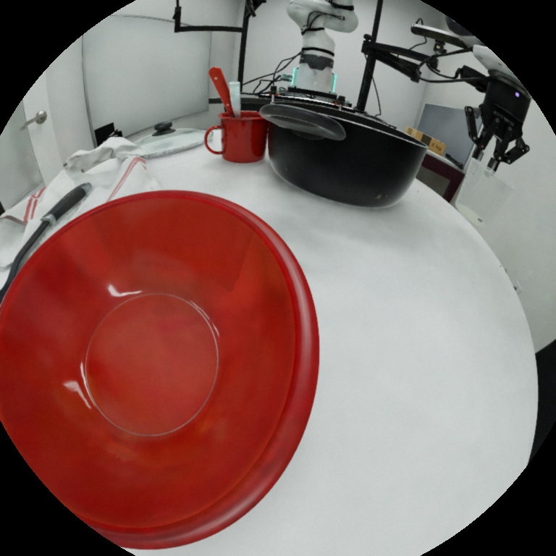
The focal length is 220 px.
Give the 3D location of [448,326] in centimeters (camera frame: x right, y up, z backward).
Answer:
(15.8, -4.5, -15.2)

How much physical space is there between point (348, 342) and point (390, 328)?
40 millimetres

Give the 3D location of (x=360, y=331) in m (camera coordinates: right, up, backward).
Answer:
(0.059, -0.039, -0.144)

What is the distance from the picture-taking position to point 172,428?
0.075 m

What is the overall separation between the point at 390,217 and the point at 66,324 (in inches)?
13.77

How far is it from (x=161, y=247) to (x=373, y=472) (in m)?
0.189

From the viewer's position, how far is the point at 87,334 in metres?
0.094

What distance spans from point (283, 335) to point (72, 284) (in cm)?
13.3

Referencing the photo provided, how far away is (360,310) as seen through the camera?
15.5cm

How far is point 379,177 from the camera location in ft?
0.689

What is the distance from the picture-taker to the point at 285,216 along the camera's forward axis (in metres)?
0.225

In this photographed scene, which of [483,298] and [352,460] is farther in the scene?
[483,298]

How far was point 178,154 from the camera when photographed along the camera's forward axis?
346mm

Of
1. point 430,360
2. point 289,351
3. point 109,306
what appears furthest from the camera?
point 430,360

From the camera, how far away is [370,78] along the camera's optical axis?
0.501 meters

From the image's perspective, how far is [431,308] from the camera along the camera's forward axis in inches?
6.45

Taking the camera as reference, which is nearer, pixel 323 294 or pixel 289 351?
pixel 289 351
